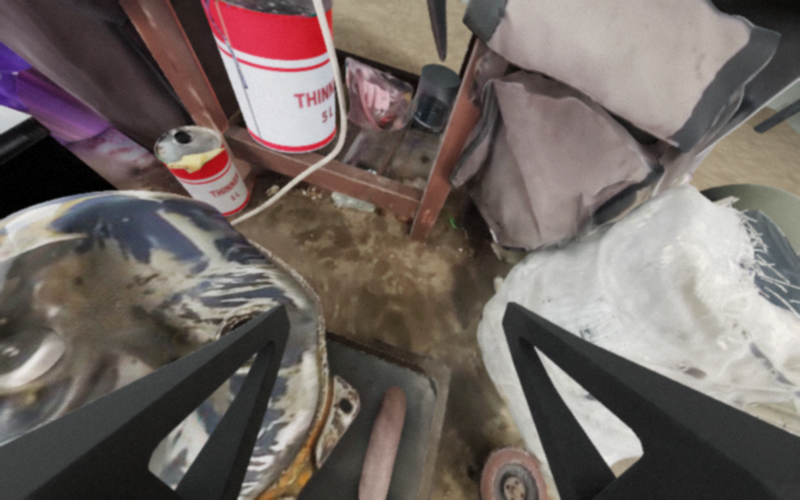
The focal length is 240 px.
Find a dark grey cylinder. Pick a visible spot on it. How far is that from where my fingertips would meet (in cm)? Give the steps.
Where the fingertips would meet: pixel (397, 315), depth ≈ 11.0 cm
Dark grey cylinder: pixel (430, 98), depth ≈ 59.2 cm
Forward = object depth - fingertip depth = 59.2 - 11.0 = 48.2 cm
Right of the fingertips ≈ 7.7 cm
Down from the fingertips ≈ -40.2 cm
Distance = sqrt(forward^2 + right^2 + down^2) = sqrt(48.2^2 + 7.7^2 + (-40.2)^2) = 63.2 cm
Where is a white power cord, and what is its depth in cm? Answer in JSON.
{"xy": [323, 17], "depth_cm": 21.6}
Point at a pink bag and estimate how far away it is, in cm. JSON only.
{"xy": [372, 99], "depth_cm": 56.3}
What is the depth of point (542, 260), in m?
0.438
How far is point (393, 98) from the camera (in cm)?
55.9
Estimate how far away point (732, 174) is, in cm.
116.5
